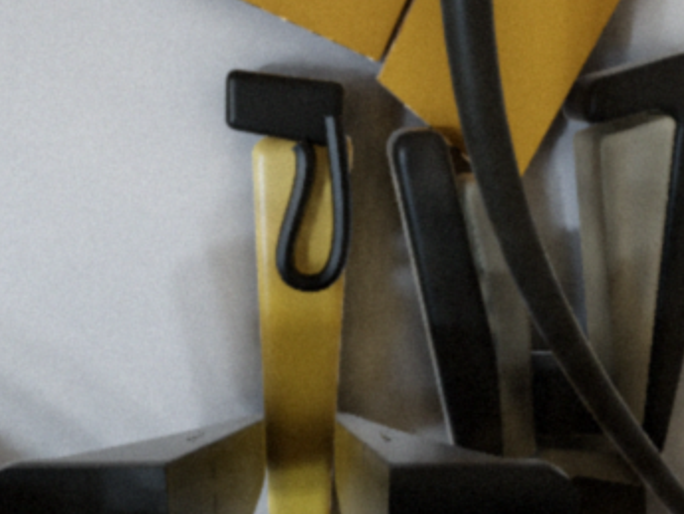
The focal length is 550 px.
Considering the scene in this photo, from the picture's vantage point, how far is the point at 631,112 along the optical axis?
11.6cm

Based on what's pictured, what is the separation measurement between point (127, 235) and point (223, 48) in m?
0.050

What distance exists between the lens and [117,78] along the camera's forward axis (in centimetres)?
12.7

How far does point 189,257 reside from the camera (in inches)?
5.48

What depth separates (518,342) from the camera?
0.129m

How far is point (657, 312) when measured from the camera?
13.0 centimetres

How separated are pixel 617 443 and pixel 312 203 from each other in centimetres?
8.9

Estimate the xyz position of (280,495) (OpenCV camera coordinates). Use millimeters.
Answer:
(-17, 65, 145)

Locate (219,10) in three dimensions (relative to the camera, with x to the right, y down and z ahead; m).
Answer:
(-0.027, -0.052, 0.123)

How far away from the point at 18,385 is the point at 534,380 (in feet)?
0.453

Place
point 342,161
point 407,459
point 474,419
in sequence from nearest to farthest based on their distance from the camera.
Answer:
1. point 407,459
2. point 342,161
3. point 474,419

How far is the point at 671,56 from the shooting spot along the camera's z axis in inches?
4.52

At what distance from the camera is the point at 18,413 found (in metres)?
0.152

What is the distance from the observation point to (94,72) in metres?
0.126

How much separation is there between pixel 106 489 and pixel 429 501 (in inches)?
1.91

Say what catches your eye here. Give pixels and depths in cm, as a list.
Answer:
- yellow utility knife (306,243): 12.4 cm

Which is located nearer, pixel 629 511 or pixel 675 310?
pixel 675 310

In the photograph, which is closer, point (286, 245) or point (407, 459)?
point (407, 459)
